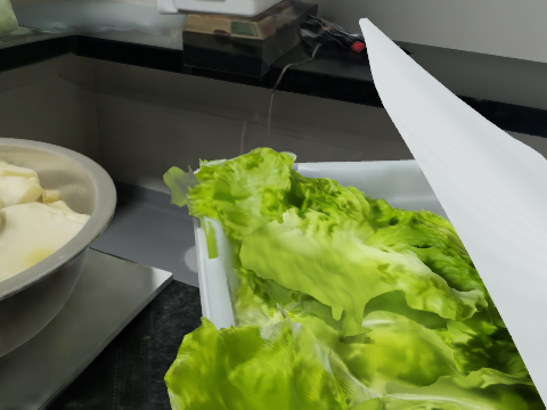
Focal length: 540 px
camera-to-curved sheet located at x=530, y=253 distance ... 0.26 meters
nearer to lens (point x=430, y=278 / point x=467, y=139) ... Point x=467, y=139
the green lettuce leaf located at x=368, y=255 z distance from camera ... 0.38 meters
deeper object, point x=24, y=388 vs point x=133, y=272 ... Point x=133, y=272
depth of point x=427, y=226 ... 0.47 meters
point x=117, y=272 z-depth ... 0.56 meters
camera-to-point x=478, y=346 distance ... 0.37 meters
